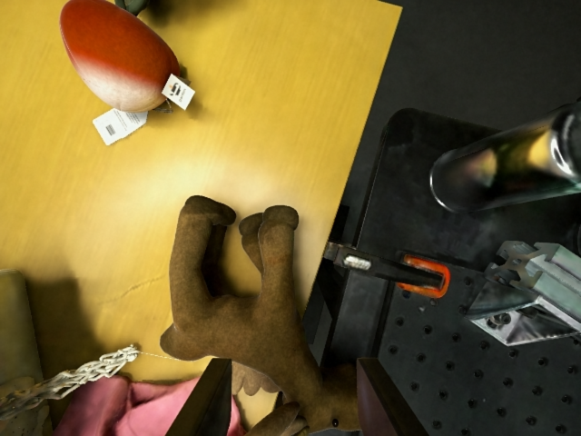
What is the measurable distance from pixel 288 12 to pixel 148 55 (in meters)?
0.152

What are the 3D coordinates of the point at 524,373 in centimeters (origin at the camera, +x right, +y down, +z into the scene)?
(20.6, 13.7, 17.9)

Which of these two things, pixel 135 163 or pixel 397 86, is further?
pixel 397 86

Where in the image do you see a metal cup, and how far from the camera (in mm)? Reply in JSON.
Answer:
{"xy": [458, 187], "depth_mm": 171}

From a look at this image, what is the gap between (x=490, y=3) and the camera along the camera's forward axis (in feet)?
3.164

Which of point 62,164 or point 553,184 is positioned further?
point 62,164

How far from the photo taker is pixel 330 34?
0.214 m

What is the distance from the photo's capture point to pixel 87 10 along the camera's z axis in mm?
145

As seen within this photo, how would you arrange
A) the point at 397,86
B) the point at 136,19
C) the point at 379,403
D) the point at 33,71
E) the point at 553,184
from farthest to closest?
1. the point at 397,86
2. the point at 33,71
3. the point at 136,19
4. the point at 553,184
5. the point at 379,403

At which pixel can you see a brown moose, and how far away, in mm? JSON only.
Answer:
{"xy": [219, 325], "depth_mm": 142}

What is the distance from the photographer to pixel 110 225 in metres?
0.211

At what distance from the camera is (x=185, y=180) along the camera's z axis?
0.691ft

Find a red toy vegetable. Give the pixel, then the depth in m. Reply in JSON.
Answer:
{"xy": [89, 40], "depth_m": 0.147}

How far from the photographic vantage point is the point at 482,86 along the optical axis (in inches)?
37.21

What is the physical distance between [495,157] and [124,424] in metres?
0.360

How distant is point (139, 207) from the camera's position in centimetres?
21.1

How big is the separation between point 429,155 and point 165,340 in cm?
28.3

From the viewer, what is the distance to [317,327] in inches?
34.61

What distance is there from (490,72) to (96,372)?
1.576m

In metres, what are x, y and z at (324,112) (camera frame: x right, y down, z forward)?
(0.035, -0.109, 0.210)
